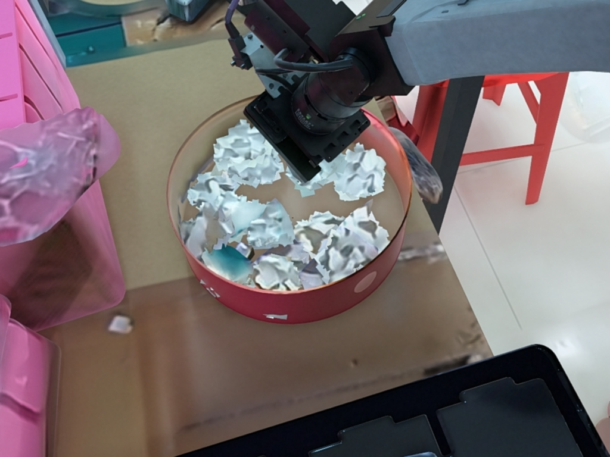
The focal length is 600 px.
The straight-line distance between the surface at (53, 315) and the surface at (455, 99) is 74.9 cm.
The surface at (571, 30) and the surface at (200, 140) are 48.8 cm apart.
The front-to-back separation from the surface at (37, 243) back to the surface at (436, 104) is 74.8 cm.
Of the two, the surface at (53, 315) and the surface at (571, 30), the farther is the surface at (53, 315).
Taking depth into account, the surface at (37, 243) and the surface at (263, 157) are 29.9 cm apart.
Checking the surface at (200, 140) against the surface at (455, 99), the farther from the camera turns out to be the surface at (455, 99).
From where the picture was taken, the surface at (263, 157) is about 75.1 cm away.
